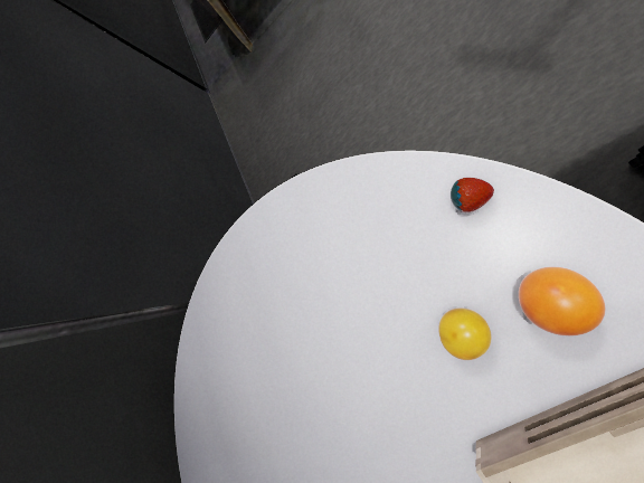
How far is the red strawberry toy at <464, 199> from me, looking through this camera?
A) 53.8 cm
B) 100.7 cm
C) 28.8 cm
C
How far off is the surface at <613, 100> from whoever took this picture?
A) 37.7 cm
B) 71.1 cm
B
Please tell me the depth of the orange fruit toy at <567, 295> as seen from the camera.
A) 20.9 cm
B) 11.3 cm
A
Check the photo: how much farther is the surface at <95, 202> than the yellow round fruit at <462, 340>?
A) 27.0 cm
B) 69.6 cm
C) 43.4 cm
B
